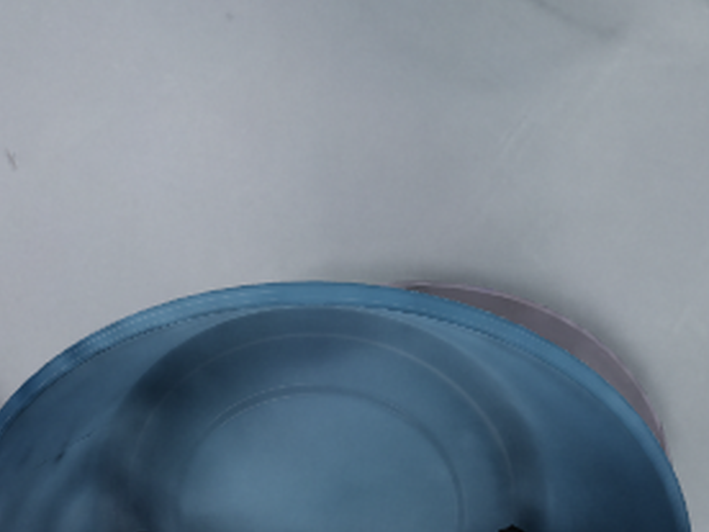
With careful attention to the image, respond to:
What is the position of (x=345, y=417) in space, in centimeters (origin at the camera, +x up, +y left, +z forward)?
(-3.0, 0.2, 10.6)

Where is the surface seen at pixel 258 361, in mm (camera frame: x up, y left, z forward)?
(-19, 19, 106)

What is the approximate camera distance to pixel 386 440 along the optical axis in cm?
10.7

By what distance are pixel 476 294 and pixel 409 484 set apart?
0.111 m

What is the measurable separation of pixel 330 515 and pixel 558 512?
0.048 meters

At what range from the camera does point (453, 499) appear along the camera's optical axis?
0.108 meters

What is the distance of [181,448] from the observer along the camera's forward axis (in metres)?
0.106

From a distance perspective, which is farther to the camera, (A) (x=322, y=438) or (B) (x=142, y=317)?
(A) (x=322, y=438)

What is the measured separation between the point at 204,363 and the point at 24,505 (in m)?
0.046

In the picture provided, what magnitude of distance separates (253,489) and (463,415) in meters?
0.047

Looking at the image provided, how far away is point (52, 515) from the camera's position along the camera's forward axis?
0.080 metres

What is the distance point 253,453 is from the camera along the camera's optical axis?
10.6 cm

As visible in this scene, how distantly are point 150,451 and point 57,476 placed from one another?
0.088 ft

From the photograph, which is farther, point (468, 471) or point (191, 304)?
point (468, 471)

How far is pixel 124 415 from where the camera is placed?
0.333ft

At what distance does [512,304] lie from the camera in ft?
0.686

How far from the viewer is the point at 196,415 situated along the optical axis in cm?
10.6

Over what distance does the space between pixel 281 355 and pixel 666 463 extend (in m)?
0.073

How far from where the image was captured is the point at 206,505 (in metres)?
0.106

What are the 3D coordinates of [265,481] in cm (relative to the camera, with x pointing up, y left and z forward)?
(-4.5, 1.8, 10.6)
